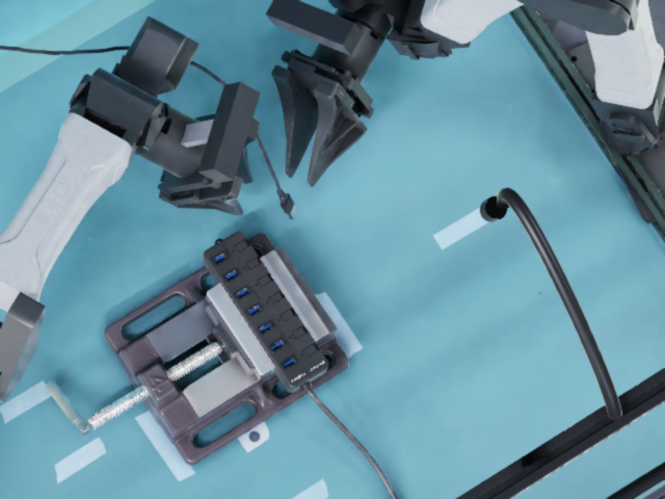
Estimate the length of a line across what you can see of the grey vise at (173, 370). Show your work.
Actual span ≈ 16.5 cm
Edges: (135, 308), (222, 448)
Span in pixels = sqrt((222 - 135)^2 + (448 - 308)^2) = 165 px
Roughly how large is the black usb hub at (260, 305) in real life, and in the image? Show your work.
Actual span ≈ 17.0 cm
Edges: (217, 239), (310, 381)
Span in pixels = sqrt((310 - 217)^2 + (381 - 239)^2) = 170 px
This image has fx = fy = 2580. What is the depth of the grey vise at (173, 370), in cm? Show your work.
Distance = focal length * actual span / span in pixels = 2580 * 16.5 / 165 = 258.0 cm
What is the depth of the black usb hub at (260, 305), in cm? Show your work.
Distance = focal length * actual span / span in pixels = 2580 * 17.0 / 170 = 258.0 cm
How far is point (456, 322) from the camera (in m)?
2.618
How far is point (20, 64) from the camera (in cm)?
264.3
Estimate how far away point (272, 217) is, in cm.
262.8
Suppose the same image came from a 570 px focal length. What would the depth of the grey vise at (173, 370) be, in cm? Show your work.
Distance = focal length * actual span / span in pixels = 570 * 16.5 / 165 = 57.0 cm
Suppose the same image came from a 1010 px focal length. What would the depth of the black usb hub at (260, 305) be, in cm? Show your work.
Distance = focal length * actual span / span in pixels = 1010 * 17.0 / 170 = 101.0 cm
